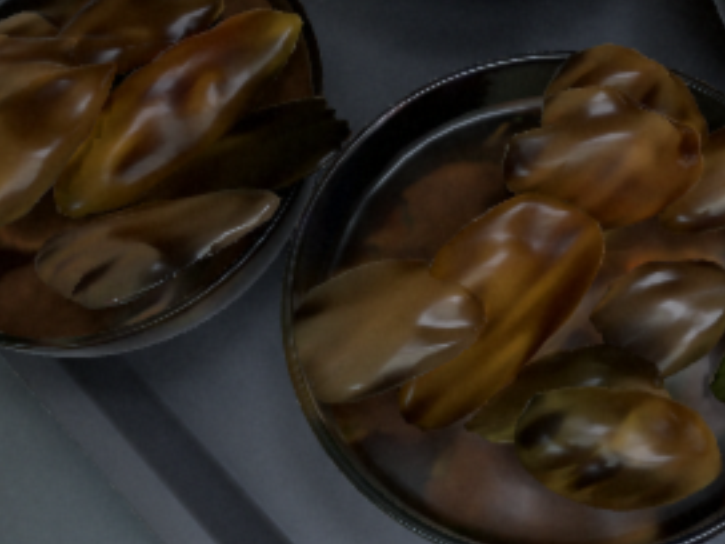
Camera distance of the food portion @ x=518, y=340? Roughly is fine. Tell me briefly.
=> That's 21 cm.
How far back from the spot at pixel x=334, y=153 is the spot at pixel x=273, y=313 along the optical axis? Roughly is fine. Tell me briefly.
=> by 5 cm
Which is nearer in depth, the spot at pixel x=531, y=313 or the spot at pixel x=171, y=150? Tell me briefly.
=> That would be the spot at pixel x=531, y=313.
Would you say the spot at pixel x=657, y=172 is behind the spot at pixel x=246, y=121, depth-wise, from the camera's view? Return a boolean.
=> False
